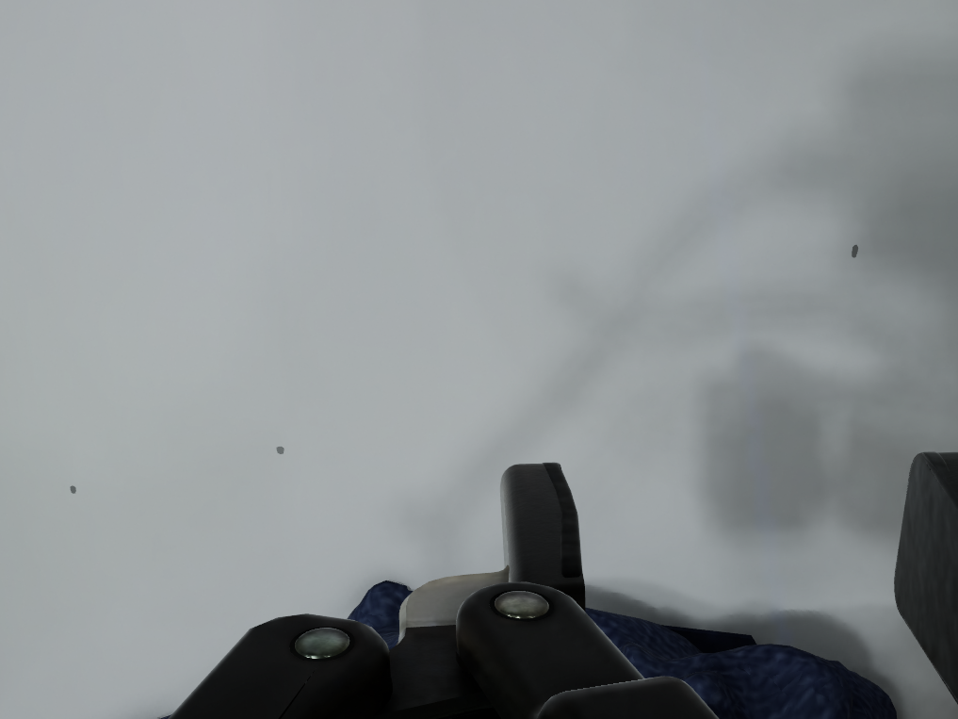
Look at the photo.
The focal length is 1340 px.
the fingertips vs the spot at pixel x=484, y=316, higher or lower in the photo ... Lower
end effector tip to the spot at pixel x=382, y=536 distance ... 0.21 m
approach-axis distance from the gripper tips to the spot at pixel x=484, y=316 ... 0.18 m
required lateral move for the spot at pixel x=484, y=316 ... Left
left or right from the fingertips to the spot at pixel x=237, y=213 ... Left
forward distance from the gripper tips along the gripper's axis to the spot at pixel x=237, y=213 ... 0.19 m
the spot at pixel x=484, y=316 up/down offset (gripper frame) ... Down by 0.02 m
